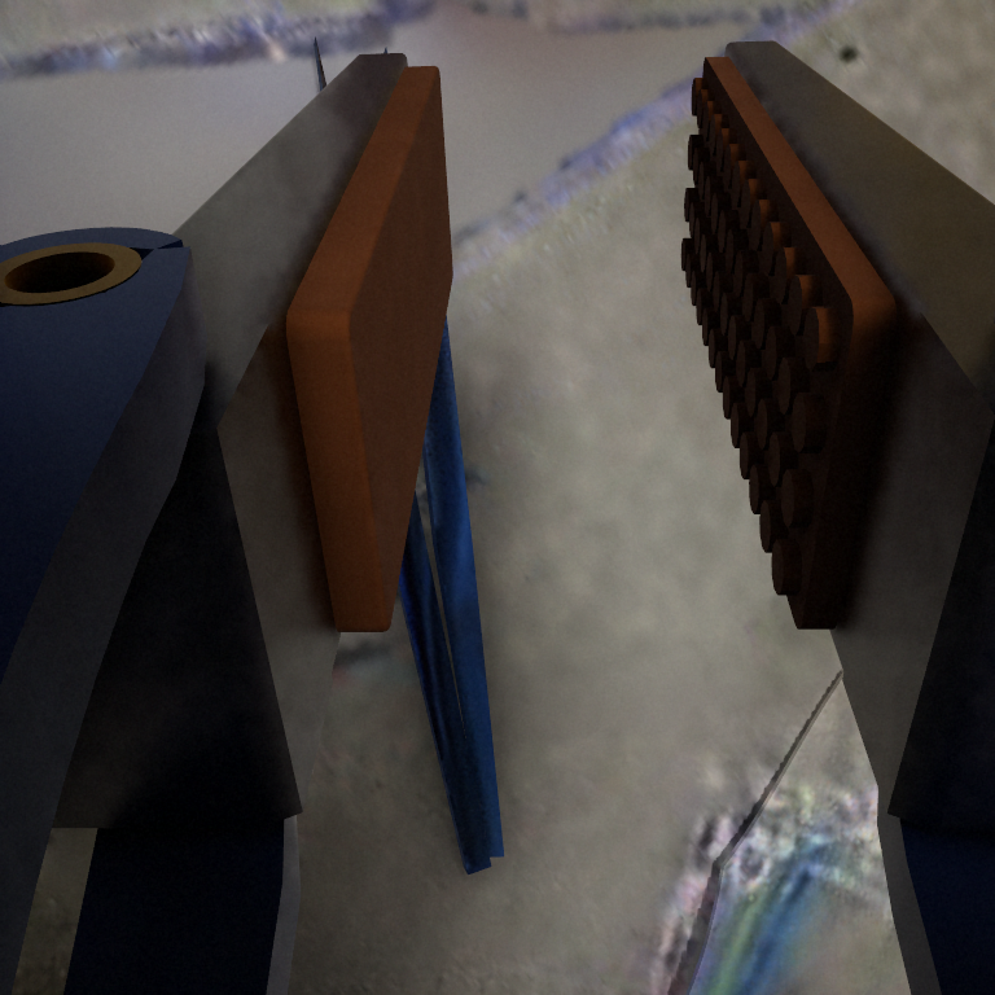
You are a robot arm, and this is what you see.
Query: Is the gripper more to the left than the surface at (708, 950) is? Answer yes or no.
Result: Yes.
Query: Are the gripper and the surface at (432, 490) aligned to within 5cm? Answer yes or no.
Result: No.
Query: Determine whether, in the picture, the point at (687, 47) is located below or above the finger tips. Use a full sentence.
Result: The point at (687, 47) appears above the finger tips in the picture.
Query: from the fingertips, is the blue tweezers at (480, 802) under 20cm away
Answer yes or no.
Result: Yes.
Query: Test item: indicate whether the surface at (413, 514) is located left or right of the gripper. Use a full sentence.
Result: To center on the surface at (413, 514), the arm must translate left.
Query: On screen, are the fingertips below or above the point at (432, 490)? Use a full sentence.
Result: In the picture, the fingertips are above the point at (432, 490).
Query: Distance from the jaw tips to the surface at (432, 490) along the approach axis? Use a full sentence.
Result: Counting only the direction the gripper points, the surface at (432, 490) is ahead of the jaw tips by 42mm.
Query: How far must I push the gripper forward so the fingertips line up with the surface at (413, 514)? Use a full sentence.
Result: The forward distance from the fingertips along the approach axis to the surface at (413, 514) is 39mm.
